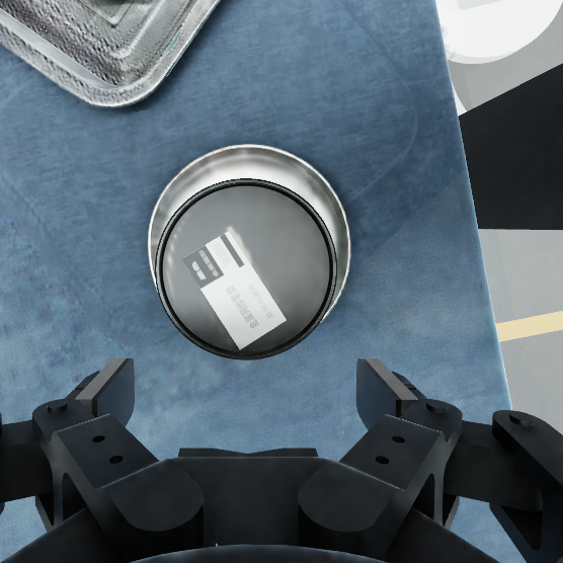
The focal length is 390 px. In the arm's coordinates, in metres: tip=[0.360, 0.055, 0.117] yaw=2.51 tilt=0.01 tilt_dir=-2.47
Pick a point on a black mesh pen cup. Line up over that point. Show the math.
Black mesh pen cup: pixel (234, 263)
Going straight down, the gripper lands at: (244, 359)
Offset right in the image: about -0.004 m
Offset up in the image: about 0.043 m
Image right, in the arm's axes = (cos(yaw), sin(yaw)) = (cos(2.51), sin(2.51)) = (-0.807, 0.590)
Image up, in the arm's axes = (-sin(yaw), cos(yaw)) = (-0.590, -0.807)
Move = offset right * image right + offset up * image up = -0.004 * (-0.807, 0.590) + 0.043 * (-0.590, -0.807) = (-0.022, -0.037) m
Target = tip + move = (0.360, 0.055) + (-0.022, -0.037) = (0.338, 0.018) m
Length of the move = sqrt((-0.022)^2 + (-0.037)^2) = 0.043 m
Lined up before the move (within 0.02 m)? 0.043 >= 0.02, so no
